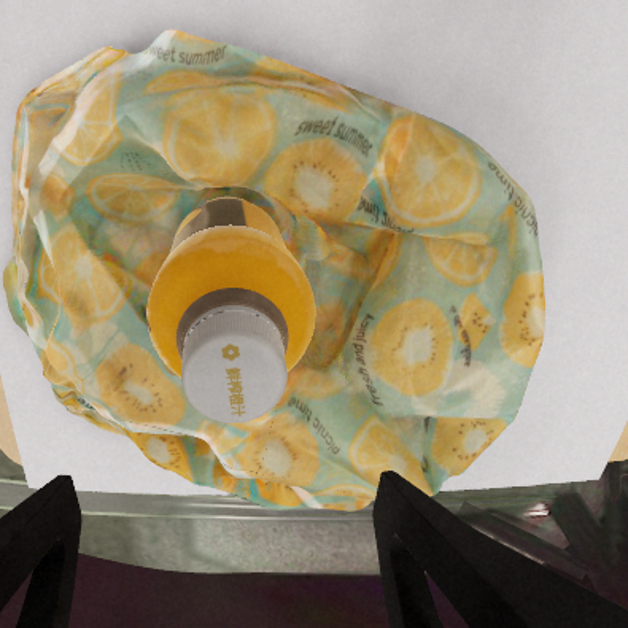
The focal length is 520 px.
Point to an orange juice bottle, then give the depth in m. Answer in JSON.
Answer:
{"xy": [202, 275], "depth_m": 0.161}

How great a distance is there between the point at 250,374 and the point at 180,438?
0.148 metres

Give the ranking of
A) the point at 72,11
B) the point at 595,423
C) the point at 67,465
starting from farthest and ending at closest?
the point at 595,423, the point at 67,465, the point at 72,11

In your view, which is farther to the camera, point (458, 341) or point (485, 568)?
point (458, 341)

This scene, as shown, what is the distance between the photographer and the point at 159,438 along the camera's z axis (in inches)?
10.46

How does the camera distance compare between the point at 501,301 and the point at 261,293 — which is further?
the point at 501,301

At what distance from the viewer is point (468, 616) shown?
2.63 inches

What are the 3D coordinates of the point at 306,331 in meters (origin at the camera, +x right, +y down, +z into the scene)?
(-0.003, 0.006, 0.178)

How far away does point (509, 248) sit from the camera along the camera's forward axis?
0.807 ft

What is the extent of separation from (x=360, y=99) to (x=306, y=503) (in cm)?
23.1

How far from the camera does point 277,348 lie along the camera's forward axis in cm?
14.3

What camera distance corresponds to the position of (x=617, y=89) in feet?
0.930

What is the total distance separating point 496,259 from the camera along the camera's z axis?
26.0 centimetres

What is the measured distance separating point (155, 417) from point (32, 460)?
0.507 ft

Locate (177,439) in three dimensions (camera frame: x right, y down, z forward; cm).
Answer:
(-7.4, 6.8, 26.9)

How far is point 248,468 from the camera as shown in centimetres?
25.8

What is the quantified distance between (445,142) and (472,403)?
125 millimetres

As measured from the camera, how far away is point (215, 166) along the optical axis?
0.616 ft
